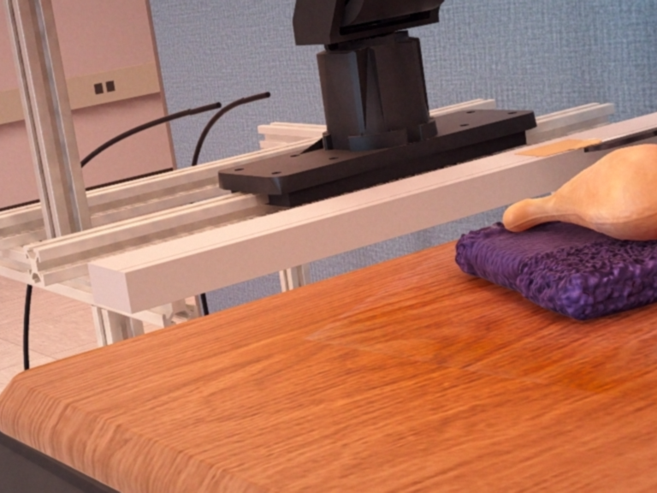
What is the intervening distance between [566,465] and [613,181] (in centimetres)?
17.5

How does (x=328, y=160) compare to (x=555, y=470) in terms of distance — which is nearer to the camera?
(x=555, y=470)

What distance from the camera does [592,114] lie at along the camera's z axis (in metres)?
0.959

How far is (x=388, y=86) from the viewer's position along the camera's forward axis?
33.00 inches

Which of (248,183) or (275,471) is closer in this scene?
(275,471)

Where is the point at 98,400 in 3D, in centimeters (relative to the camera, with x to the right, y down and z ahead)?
(-8.0, 5.4, 50.2)

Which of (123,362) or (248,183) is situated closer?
(123,362)

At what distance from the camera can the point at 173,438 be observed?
0.451 m

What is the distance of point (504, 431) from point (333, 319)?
0.158 metres

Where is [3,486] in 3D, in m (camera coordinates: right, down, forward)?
(-0.242, 0.179, 1.075)

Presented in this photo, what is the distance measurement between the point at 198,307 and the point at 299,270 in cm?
64.3

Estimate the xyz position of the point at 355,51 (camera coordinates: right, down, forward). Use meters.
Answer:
(0.016, -0.113, 0.834)

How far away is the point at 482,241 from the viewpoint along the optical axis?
58.7 cm

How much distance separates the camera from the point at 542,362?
473 millimetres

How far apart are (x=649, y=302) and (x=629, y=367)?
6.7cm

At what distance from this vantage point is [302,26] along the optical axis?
84.2 centimetres

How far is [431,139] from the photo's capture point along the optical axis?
85.3 cm

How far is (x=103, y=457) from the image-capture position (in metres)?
0.468

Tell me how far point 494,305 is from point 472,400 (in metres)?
0.110

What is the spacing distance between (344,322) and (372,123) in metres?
0.303

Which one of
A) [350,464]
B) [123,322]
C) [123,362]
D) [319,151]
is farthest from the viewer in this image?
[319,151]

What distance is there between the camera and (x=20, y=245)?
867mm

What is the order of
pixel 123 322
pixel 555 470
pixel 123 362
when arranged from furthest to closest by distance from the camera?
1. pixel 123 322
2. pixel 123 362
3. pixel 555 470
